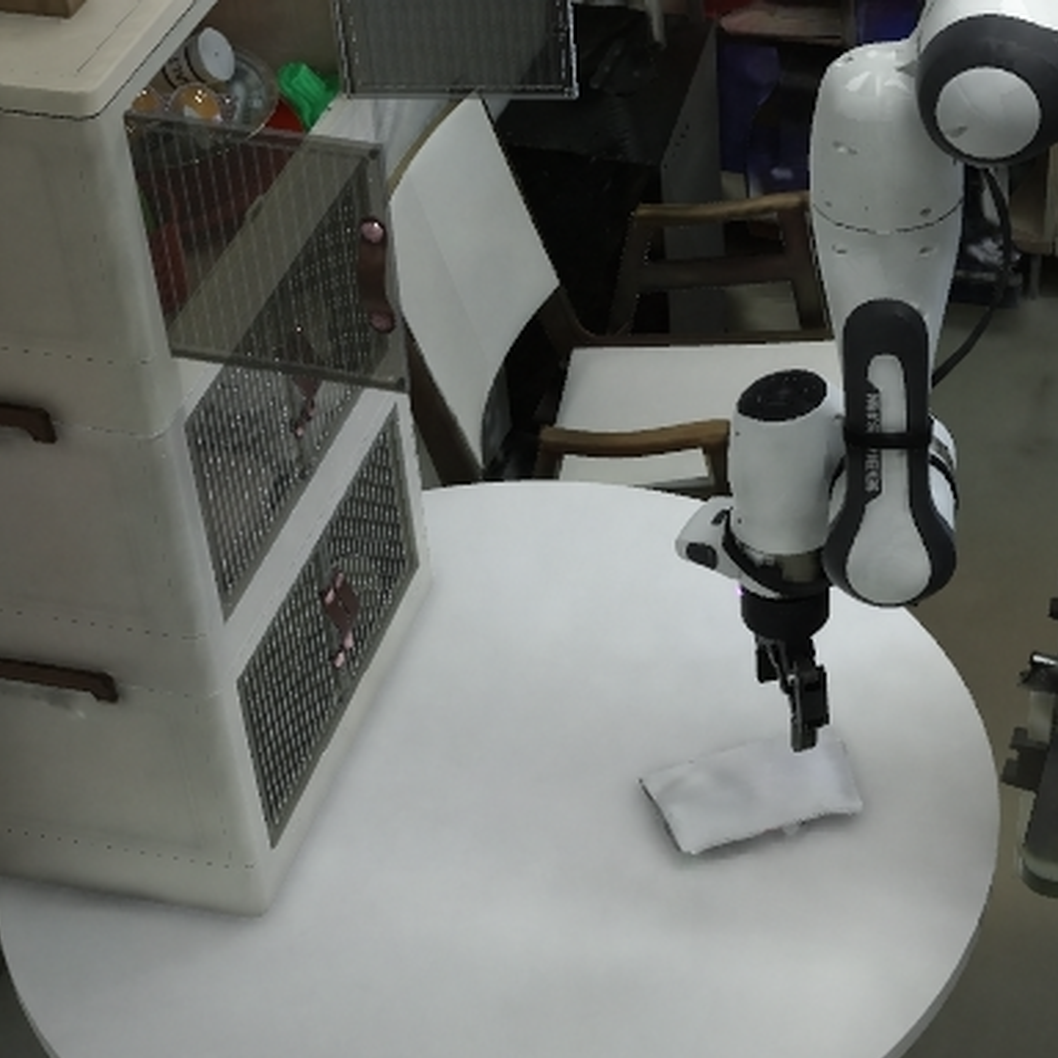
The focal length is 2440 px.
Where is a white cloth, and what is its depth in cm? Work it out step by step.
Pixel: (714, 811)
Edge pixels: (661, 820), (848, 765)
Size in the image = √((848 - 661)² + (820 - 765)²) = 195 px
True size ≈ 18.4 cm
Distance = focal length × true size / size in the image = 2440 × 18.4 / 195 = 230.2 cm
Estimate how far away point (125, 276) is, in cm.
170.1
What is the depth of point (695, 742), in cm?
230.4
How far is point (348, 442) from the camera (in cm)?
217.7
